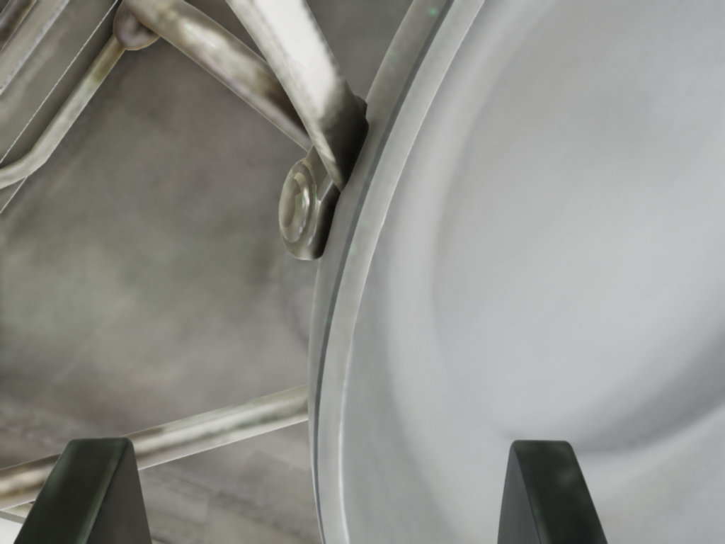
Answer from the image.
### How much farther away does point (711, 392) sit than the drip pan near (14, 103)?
approximately 66 mm

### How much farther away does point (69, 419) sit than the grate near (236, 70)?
approximately 77 mm

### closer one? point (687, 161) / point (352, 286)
point (352, 286)

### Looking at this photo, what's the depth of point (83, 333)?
approximately 180 mm

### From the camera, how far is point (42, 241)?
approximately 166 mm

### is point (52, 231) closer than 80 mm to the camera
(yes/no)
no

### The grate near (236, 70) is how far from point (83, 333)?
approximately 96 mm

